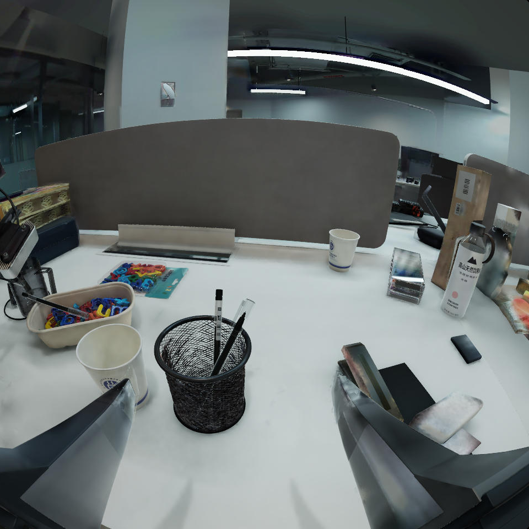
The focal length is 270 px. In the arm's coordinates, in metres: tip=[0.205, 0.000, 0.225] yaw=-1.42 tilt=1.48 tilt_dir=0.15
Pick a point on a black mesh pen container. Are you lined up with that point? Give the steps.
Black mesh pen container: at (185, 394)
Going straight down, the gripper lands at: (236, 497)
Error right in the image ~ -0.046 m
Error up in the image ~ 0.074 m
Image right, in the arm's axes = (cos(yaw), sin(yaw)) = (cos(-1.42), sin(-1.42)) = (0.150, -0.989)
Image up, in the arm's axes = (-sin(yaw), cos(yaw)) = (0.989, 0.150)
Move = error right * image right + error up * image up = -0.046 * (0.150, -0.989) + 0.074 * (0.989, 0.150) = (0.066, 0.057) m
New position = tip + move = (0.205, 0.000) + (0.066, 0.057) = (0.271, 0.057) m
Distance to move = sqrt(0.066**2 + 0.057**2) = 0.087 m
Lined up (within 0.02 m)? 0.087 >= 0.02, so no
